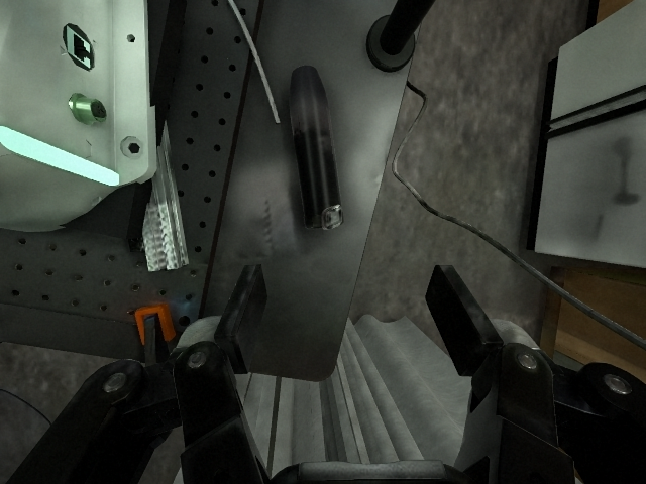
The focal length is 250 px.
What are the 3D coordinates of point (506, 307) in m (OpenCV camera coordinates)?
(0.891, 0.317, 1.203)

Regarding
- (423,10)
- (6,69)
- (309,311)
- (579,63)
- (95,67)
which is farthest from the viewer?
(579,63)

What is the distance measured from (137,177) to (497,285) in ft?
4.66

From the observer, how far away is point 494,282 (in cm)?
118.5

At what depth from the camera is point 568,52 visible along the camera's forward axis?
3.223ft

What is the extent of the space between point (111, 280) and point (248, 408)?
61.8 cm

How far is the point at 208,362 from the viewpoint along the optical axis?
66mm

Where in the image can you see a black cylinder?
[316, 198]

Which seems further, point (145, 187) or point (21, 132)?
point (145, 187)

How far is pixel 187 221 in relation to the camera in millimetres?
244

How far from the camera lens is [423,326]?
1166mm

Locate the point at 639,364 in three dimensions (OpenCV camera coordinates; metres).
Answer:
(1.076, 0.417, 0.841)

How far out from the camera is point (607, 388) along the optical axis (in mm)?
60

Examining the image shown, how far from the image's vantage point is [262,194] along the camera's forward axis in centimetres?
26.5

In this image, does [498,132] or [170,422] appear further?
[498,132]

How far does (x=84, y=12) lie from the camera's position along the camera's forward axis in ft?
0.52

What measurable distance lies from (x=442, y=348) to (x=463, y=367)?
4.292 ft

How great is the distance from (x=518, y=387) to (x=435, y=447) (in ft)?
1.93
